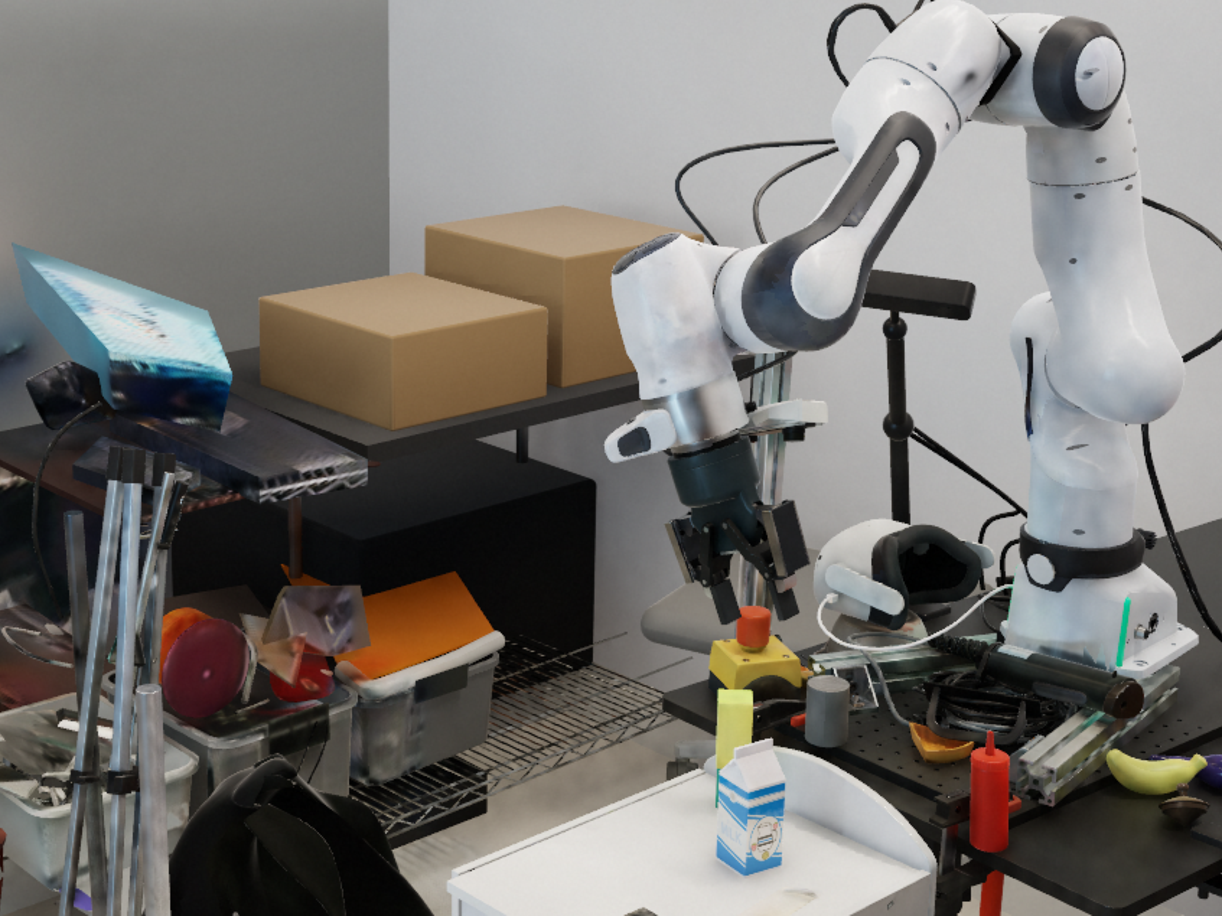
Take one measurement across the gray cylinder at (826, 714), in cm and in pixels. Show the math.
Actual span ≈ 7.3 cm
Edge pixels: (825, 747), (828, 675)
Apparent span = √((828 - 825)² + (747 - 675)²) = 72 px
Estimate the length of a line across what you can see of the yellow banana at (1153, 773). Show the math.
Actual span ≈ 8.3 cm
Edge pixels: (1111, 771), (1194, 775)
Apparent span = √((1194 - 1111)² + (775 - 771)²) = 83 px
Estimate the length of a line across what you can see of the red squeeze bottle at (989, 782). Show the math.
Actual span ≈ 11.3 cm
Edge pixels: (988, 852), (990, 731)
Apparent span = √((990 - 988)² + (852 - 731)²) = 121 px
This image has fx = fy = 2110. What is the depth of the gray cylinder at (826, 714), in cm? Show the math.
Depth = focal length × actual span / apparent span = 2110 × 7.3 / 72 = 213.9 cm
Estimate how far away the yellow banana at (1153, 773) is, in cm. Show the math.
Depth = focal length × actual span / apparent span = 2110 × 8.3 / 83 = 211.0 cm
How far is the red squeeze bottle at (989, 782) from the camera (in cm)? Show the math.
Depth = focal length × actual span / apparent span = 2110 × 11.3 / 121 = 197.0 cm
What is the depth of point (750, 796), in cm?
166.8
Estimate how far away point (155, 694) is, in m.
2.08
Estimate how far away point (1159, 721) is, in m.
2.23
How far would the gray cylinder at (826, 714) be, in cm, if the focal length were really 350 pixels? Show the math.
Depth = focal length × actual span / apparent span = 350 × 7.3 / 72 = 35.5 cm
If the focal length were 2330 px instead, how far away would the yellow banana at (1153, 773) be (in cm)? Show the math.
Depth = focal length × actual span / apparent span = 2330 × 8.3 / 83 = 233.0 cm
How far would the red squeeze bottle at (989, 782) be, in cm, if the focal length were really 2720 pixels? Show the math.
Depth = focal length × actual span / apparent span = 2720 × 11.3 / 121 = 254.0 cm
